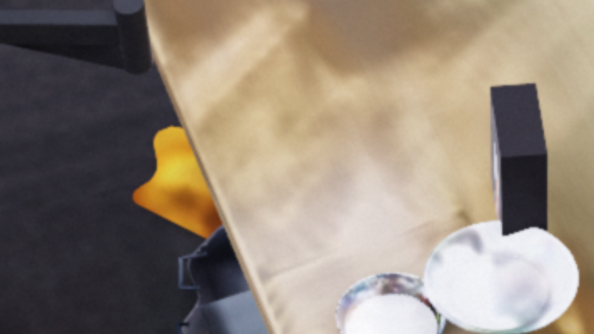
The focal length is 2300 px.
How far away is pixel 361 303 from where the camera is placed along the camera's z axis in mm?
2259

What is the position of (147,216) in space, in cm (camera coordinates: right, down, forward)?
(-21.4, 7.1, 328.9)

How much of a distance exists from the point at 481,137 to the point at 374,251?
0.194 meters

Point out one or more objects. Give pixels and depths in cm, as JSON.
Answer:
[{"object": "black carton", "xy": [518, 201], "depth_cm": 222.1}, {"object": "white bowl", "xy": [474, 264], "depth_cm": 224.9}, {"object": "small shiny metal pan", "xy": [364, 311], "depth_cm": 225.1}]

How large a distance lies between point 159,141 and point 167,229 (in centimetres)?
18.0

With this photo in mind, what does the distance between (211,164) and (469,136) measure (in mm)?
273

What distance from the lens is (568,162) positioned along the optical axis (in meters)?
2.381

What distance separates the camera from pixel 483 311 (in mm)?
2205

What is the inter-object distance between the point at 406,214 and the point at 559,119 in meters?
0.209

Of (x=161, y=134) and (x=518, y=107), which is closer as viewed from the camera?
(x=518, y=107)

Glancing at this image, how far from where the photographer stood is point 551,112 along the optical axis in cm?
243.5

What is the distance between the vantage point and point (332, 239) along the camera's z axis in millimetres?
2326

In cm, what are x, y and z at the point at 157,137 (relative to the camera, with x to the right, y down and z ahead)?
(-20.6, -4.3, 340.0)

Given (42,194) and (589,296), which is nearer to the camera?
(589,296)

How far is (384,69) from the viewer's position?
2.501 m

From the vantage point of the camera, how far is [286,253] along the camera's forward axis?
2.317 m

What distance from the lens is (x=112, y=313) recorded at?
3161 mm

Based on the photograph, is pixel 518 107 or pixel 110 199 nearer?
pixel 518 107
